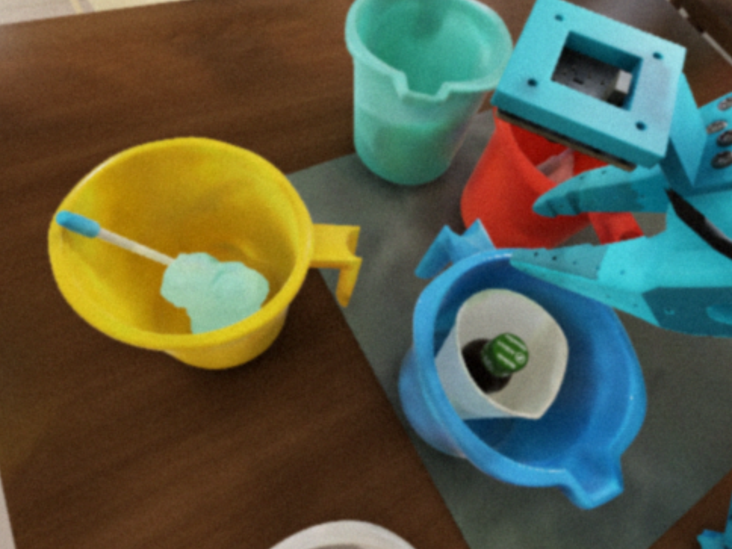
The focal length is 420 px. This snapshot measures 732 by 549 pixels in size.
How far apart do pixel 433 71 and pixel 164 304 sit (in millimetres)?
308

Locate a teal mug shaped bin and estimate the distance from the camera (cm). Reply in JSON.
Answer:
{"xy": [421, 53], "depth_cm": 38.6}

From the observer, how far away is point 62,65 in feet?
1.300

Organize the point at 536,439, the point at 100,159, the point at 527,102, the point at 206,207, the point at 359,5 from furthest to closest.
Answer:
the point at 100,159 > the point at 359,5 > the point at 206,207 > the point at 536,439 > the point at 527,102

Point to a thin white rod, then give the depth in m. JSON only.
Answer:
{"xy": [86, 229], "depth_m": 0.209}

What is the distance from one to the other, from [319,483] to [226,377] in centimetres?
9.9

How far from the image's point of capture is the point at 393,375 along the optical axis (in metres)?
0.322

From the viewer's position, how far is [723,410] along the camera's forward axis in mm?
357

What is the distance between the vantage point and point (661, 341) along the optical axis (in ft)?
1.236

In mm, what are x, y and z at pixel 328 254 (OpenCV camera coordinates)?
(-20, -10, 231)

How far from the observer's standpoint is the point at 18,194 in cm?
33.7

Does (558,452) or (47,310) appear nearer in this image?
(558,452)

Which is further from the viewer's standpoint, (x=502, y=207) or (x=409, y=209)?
(x=409, y=209)

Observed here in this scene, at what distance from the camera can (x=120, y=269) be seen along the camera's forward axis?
260 mm

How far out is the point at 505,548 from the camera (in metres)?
0.284

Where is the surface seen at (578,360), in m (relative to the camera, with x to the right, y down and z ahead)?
(0.136, 0.055, 0.265)

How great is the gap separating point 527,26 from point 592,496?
200mm

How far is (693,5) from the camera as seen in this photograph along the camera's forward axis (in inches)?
29.22

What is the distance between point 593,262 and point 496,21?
0.874 feet
